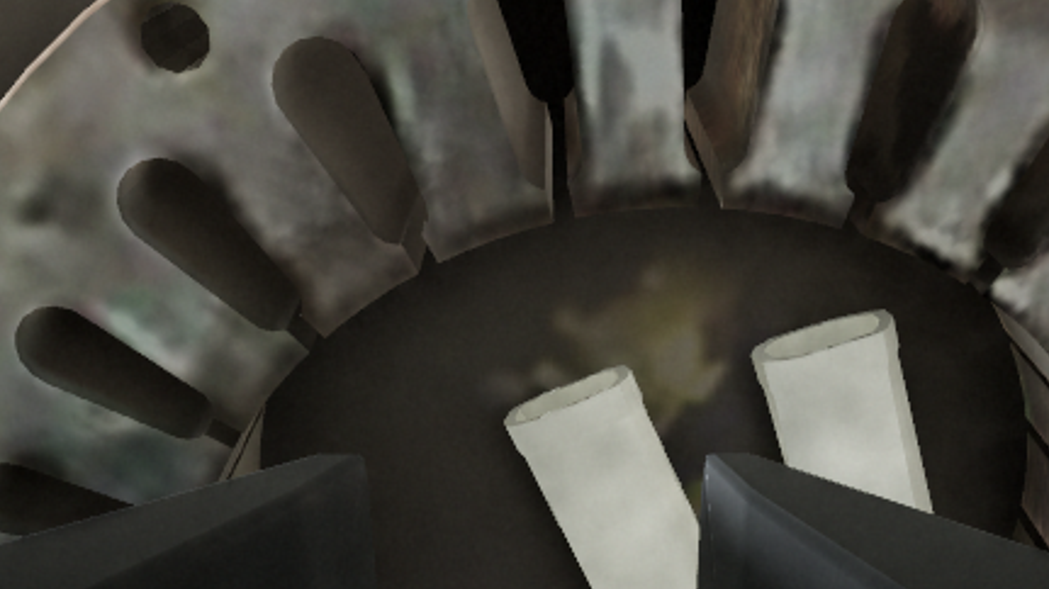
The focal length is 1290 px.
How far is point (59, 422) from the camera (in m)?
0.095
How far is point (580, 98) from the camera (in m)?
0.085
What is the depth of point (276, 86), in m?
0.086
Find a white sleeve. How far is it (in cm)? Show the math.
Position in the image: (648, 548)
Endpoints: (567, 540), (683, 489)
Size in pixels = √((683 − 567)² + (540 − 489)²) = 127 px
Real size ≈ 1.3 cm
Distance = focal length × real size ÷ size in pixels = 1290 × 1.3 ÷ 127 = 13.2 cm
